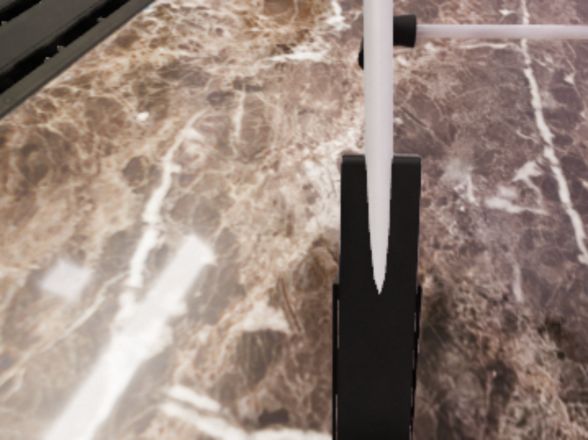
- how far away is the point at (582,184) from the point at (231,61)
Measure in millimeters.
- Around 175 mm, point to point.
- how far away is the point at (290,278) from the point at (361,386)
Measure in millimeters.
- Around 104 mm, point to point.
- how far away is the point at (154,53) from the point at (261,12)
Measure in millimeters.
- Around 69 mm, point to point.
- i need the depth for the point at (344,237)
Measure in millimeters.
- Roughly 88 mm.
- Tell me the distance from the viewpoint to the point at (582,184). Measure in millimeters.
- About 248 mm.
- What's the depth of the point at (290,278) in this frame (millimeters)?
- The point at (290,278) sits about 194 mm away.
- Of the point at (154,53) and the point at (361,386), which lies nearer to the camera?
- The point at (361,386) sits closer.
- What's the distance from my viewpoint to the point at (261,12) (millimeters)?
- 308 mm, roughly.
